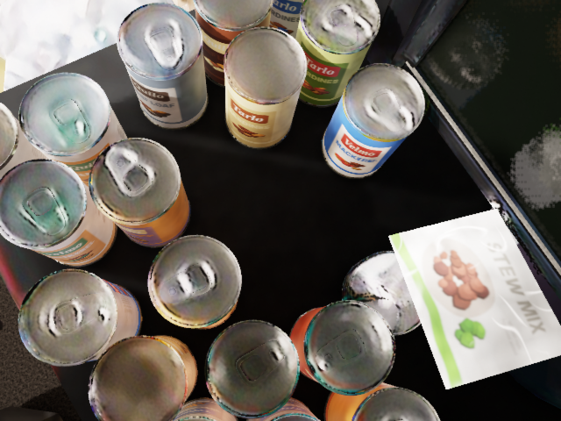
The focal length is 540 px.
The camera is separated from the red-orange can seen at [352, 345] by 31.4 cm.
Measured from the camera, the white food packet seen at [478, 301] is 32.3 cm away.
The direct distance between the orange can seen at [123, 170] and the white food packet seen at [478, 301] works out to 22.5 cm.
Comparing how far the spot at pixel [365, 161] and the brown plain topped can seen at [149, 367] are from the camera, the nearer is the brown plain topped can seen at [149, 367].
